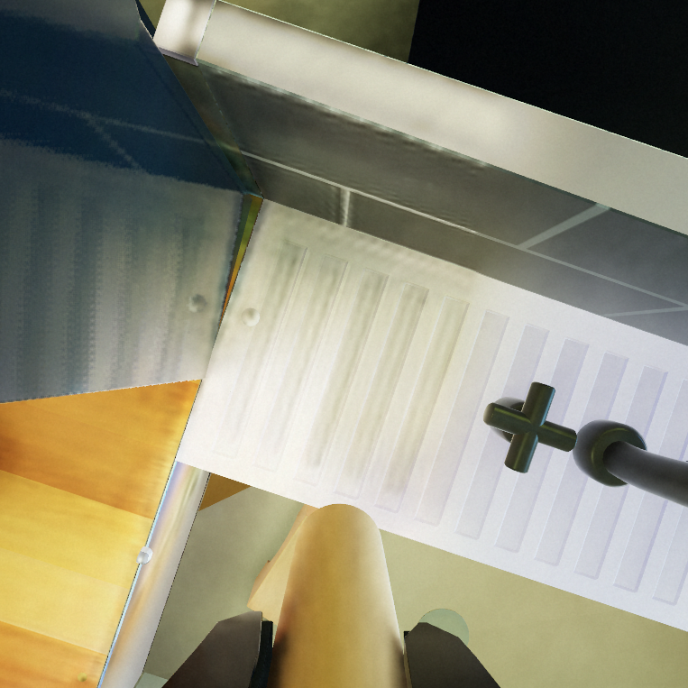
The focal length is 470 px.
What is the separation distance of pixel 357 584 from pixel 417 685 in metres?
0.030

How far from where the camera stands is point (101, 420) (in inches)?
7.74

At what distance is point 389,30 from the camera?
0.734 meters

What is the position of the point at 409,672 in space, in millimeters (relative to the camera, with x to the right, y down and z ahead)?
(12, 59, 85)

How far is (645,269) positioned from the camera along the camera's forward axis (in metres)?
0.130

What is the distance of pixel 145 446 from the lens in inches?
7.76

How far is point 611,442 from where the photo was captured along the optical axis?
187mm

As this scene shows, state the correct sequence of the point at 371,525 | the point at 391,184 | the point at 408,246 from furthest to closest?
1. the point at 408,246
2. the point at 371,525
3. the point at 391,184

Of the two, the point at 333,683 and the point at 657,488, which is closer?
the point at 333,683

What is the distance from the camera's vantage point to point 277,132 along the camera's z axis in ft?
0.400

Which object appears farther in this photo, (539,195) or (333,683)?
(539,195)

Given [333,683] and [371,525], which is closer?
[333,683]

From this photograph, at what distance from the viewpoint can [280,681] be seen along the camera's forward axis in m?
0.083

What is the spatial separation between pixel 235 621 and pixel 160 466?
0.380 ft

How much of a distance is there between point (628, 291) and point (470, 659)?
0.123 metres

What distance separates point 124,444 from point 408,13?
79.7 cm

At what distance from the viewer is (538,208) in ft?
0.375

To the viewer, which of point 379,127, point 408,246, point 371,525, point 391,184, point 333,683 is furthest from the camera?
point 408,246

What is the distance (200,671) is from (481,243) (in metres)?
0.136

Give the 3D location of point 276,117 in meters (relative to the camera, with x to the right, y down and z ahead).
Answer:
(-0.016, -0.054, 0.113)

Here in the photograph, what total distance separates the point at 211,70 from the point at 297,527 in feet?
0.747

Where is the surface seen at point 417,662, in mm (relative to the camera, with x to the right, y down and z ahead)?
(13, 59, 87)

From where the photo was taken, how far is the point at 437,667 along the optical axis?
3.36 inches
